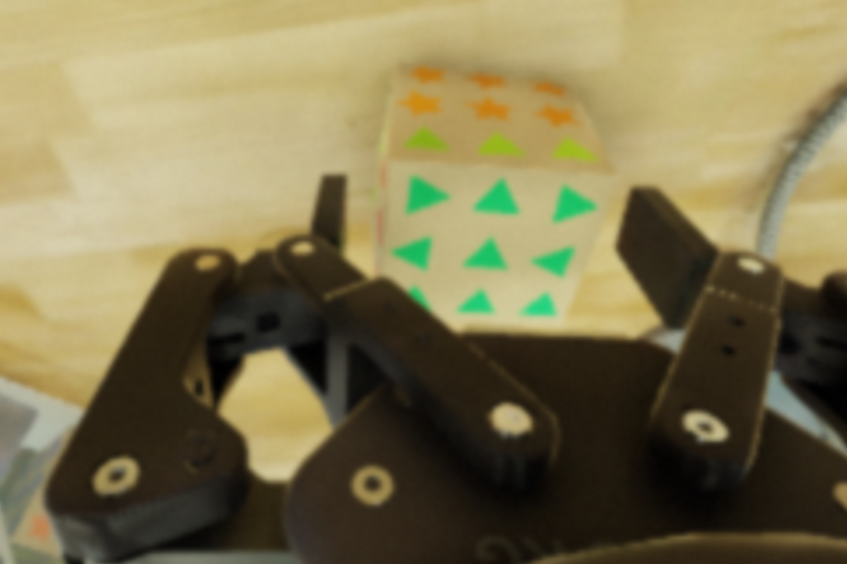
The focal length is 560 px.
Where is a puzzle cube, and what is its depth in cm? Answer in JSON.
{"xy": [533, 180], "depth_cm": 13.6}
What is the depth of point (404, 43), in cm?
17.4
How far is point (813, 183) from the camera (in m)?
0.201
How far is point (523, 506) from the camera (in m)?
0.070
